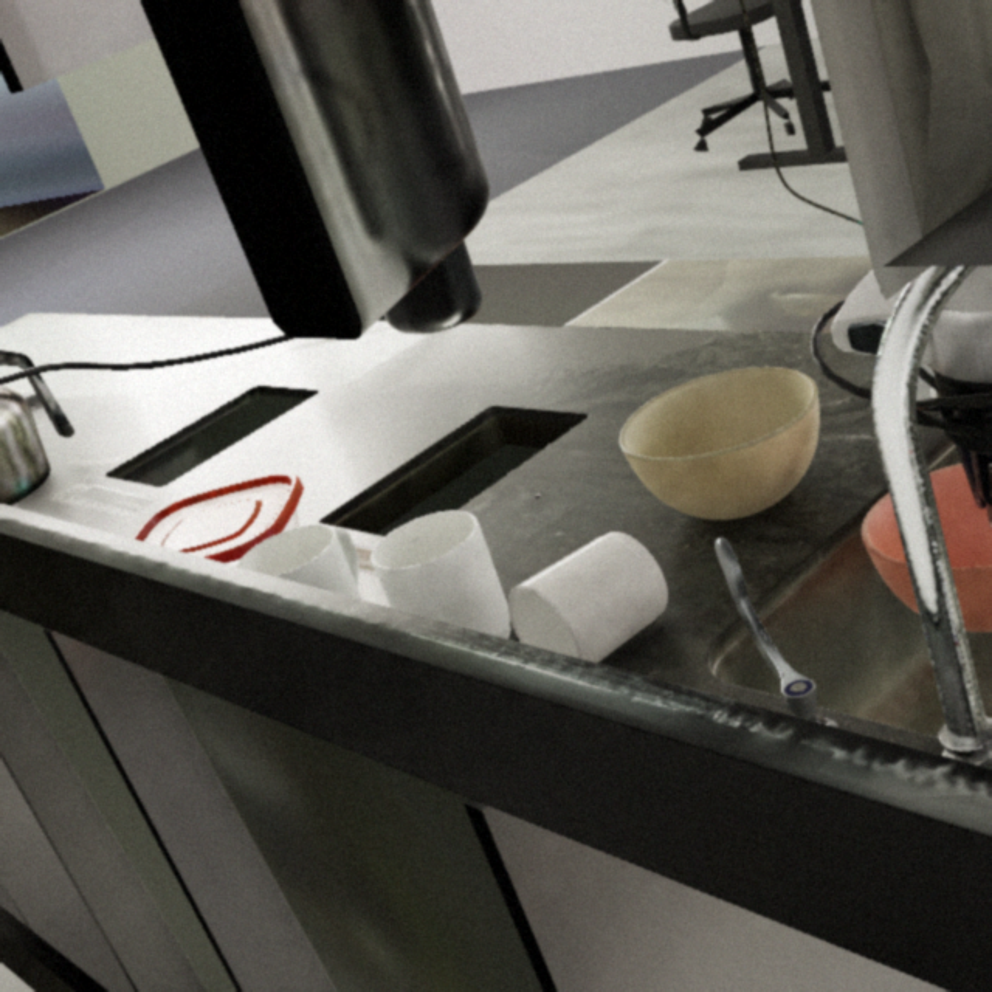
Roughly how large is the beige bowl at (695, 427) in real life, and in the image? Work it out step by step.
Actual size ≈ 13.7 cm
Opposite edges: (631, 464), (819, 427)
Size in pixels = √((819 − 631)² + (464 − 427)²) = 192 px
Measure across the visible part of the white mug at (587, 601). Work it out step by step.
Actual size ≈ 6.9 cm
Opposite edges: (562, 558), (616, 649)
Size in pixels = √((616 − 562)² + (649 − 558)²) = 106 px
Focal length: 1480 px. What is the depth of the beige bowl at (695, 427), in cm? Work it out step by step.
Distance from the camera = focal length × actual size / size in pixels = 1480 × 13.7 / 192 = 105.6 cm
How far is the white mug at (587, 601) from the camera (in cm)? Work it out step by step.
Distance from the camera = focal length × actual size / size in pixels = 1480 × 6.9 / 106 = 96.3 cm
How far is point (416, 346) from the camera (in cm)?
174.3
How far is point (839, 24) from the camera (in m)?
0.475
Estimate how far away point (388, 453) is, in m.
1.457
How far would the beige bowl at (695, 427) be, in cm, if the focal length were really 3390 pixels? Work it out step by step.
Distance from the camera = focal length × actual size / size in pixels = 3390 × 13.7 / 192 = 241.9 cm
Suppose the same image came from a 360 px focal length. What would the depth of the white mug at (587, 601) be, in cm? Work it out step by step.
Distance from the camera = focal length × actual size / size in pixels = 360 × 6.9 / 106 = 23.4 cm
